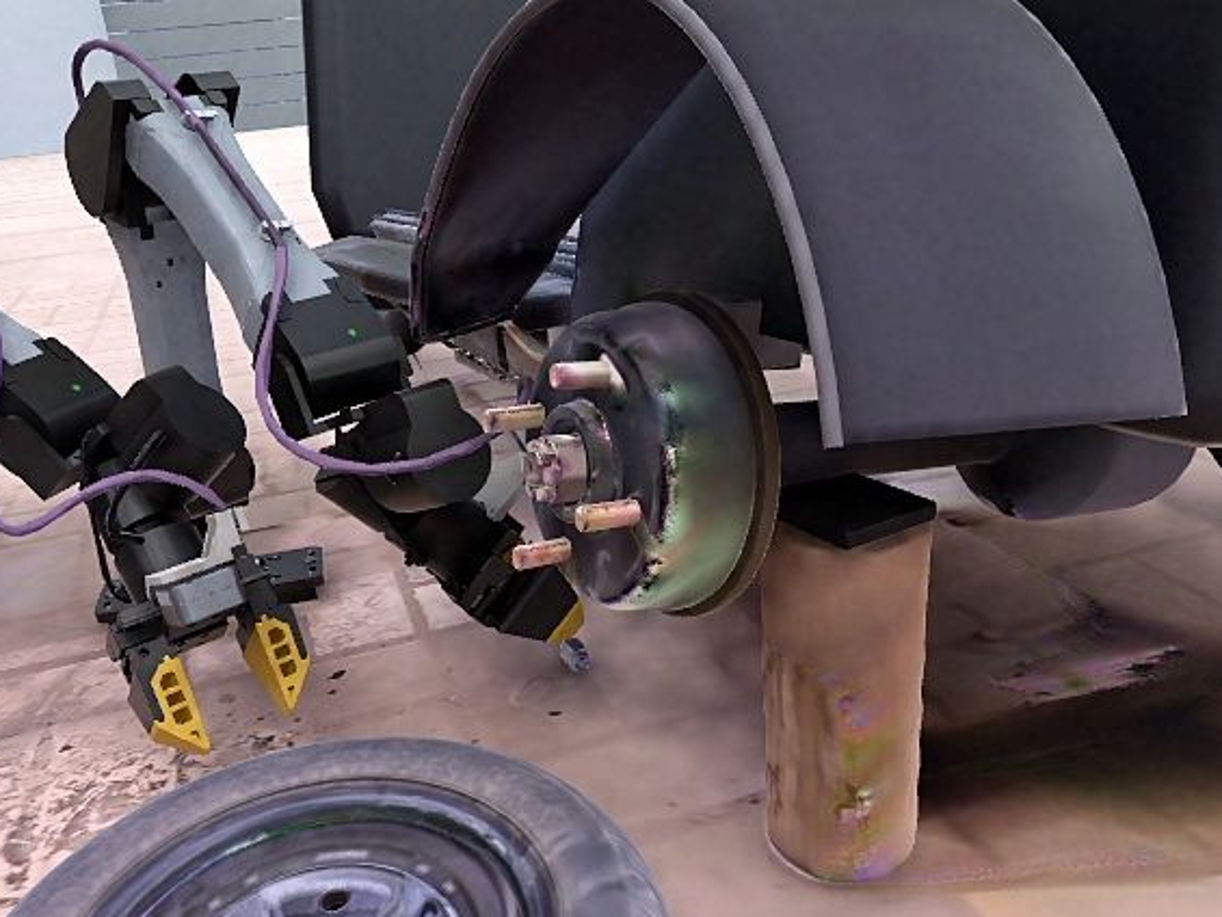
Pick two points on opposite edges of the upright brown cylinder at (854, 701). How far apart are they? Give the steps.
True size ≈ 8.2 cm
Opposite edges: (763, 700), (921, 702)
Size in the image = √((921 − 763)² + (702 − 700)²) = 158 px
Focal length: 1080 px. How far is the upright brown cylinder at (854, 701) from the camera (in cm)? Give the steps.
Distance from the camera = focal length × true size / size in the image = 1080 × 8.2 / 158 = 56.1 cm
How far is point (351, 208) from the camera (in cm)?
130.0
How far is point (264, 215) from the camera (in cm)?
67.9
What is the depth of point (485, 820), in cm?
55.8
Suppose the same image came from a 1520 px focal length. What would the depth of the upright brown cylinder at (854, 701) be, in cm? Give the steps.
Distance from the camera = focal length × true size / size in the image = 1520 × 8.2 / 158 = 78.9 cm
